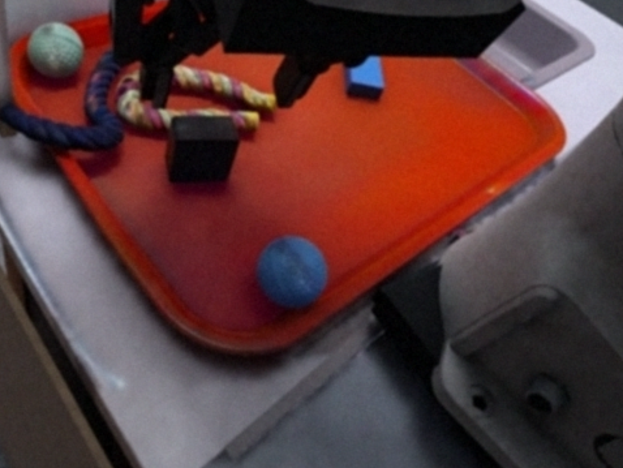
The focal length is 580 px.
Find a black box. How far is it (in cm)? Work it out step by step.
Location: (215, 151)
Opposite edges: (165, 149), (237, 149)
Size in pixels = 237 - 165 = 72 px
Physical size ≈ 4.8 cm
Depth = focal length × physical size / size in pixels = 580 × 4.8 / 72 = 38.7 cm
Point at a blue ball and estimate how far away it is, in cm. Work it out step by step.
Location: (283, 271)
Opposite edges: (291, 236), (291, 307)
Size in pixels = 307 - 236 = 71 px
Physical size ≈ 3.9 cm
Depth = focal length × physical size / size in pixels = 580 × 3.9 / 71 = 31.9 cm
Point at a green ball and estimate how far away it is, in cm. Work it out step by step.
Location: (54, 39)
Opposite edges: (27, 50), (83, 50)
Size in pixels = 83 - 27 = 56 px
Physical size ≈ 3.9 cm
Depth = focal length × physical size / size in pixels = 580 × 3.9 / 56 = 40.4 cm
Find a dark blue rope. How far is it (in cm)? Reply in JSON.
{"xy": [51, 133], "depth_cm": 36.1}
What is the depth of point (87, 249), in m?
0.35
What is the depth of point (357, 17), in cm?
16.7
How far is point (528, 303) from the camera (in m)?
0.26
